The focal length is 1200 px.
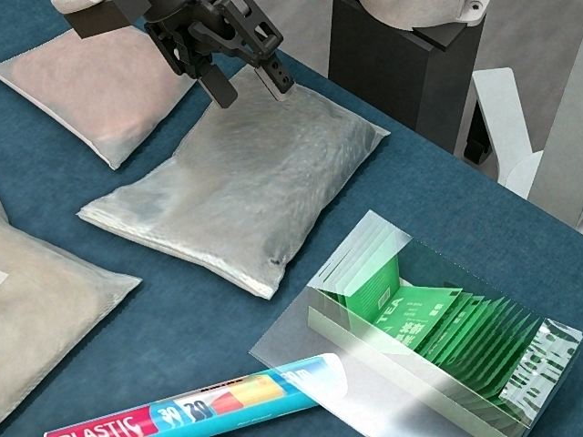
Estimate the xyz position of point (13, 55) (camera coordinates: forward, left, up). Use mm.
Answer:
(1388, 325, 190)

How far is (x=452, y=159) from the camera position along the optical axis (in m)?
1.323

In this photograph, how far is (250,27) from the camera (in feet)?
3.183

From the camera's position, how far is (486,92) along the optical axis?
2.018 m

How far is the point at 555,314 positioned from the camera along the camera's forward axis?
4.025 feet

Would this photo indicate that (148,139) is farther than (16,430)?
Yes

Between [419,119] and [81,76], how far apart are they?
0.445m

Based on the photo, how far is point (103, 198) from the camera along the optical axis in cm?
127.6

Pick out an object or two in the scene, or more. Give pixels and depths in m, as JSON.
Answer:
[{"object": "grey bag", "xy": [291, 161], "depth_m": 1.255}, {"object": "green sachet", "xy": [409, 327], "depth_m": 1.168}]

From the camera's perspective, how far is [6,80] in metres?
1.351

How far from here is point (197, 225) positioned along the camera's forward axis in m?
1.235

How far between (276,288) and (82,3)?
393 millimetres

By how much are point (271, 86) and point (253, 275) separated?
0.269 metres

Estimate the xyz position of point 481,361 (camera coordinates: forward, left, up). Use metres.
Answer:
(1.110, -0.176, -0.133)

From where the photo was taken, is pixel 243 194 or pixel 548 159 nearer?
pixel 243 194

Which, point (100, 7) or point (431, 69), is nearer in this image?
point (100, 7)

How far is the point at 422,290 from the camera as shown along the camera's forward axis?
3.966ft

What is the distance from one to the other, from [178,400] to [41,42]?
0.503 metres
